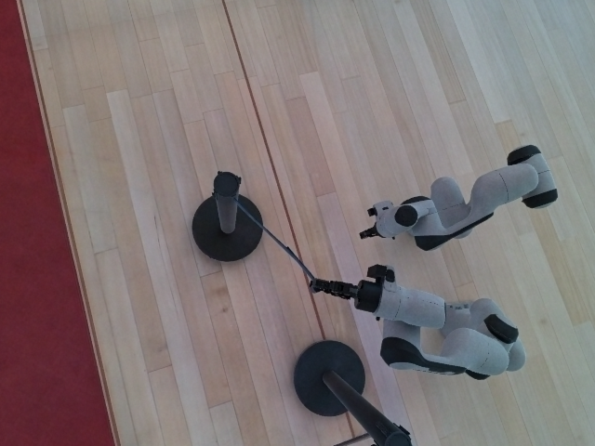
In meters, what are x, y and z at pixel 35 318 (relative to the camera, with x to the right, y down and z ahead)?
(-1.097, 0.399, 1.690)

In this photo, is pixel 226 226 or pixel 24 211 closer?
pixel 226 226

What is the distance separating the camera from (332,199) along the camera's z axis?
1927mm

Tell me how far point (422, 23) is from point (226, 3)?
103.7cm

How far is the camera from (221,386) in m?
1.73

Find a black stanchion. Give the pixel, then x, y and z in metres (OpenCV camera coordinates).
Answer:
(228,234), at (-0.309, 0.052, 1.796)

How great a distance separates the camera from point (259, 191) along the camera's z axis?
1894 millimetres

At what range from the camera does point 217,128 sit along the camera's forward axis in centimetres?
192.6

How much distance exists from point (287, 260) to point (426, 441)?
100.3 cm

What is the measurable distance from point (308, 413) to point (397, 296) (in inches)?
40.32

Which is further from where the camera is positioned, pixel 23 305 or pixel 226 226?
pixel 23 305

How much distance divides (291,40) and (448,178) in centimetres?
108.4

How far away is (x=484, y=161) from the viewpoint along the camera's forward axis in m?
2.05

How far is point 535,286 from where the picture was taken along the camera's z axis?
1.96 metres

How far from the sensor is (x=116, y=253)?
1.77 metres

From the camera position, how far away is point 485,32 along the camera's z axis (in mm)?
2189

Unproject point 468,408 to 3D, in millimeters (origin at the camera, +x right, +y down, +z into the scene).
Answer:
(771, 838, 1822)

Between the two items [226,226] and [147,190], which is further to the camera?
[147,190]
